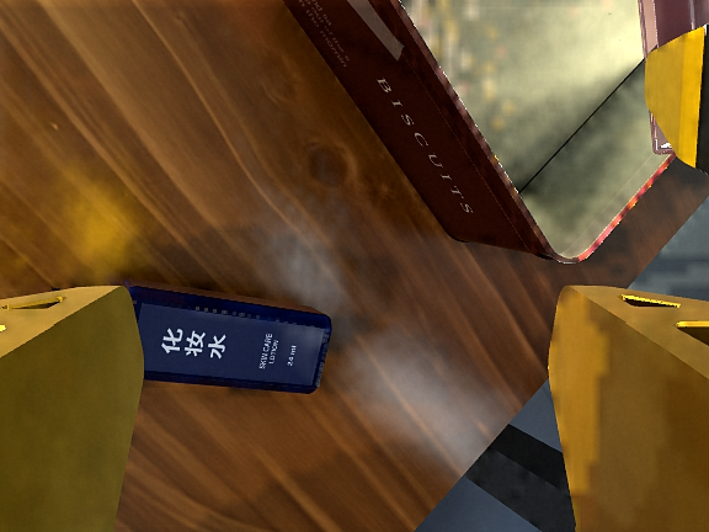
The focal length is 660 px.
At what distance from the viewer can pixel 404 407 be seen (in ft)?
0.880

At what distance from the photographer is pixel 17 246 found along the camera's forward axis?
19.5 centimetres

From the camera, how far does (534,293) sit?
29.2 cm

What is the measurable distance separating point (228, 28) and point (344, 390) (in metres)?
0.136

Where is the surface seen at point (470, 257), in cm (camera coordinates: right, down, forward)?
(4.8, -0.3, 27.2)

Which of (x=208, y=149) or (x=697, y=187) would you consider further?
(x=697, y=187)

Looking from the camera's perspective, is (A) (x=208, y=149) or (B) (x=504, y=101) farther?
(B) (x=504, y=101)

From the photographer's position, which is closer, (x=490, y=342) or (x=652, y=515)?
(x=652, y=515)

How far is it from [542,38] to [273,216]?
5.31 inches

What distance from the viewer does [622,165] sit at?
24.7cm

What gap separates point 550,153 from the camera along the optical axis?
0.281 metres

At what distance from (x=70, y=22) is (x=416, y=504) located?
220 millimetres

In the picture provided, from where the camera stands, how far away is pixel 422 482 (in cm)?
27.9

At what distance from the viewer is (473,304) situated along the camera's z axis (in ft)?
0.907

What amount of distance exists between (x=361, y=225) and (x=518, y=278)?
8.2 centimetres

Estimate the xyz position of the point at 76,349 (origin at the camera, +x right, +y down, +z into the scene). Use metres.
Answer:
(-0.028, 0.008, 0.068)

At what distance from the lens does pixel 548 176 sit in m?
0.273
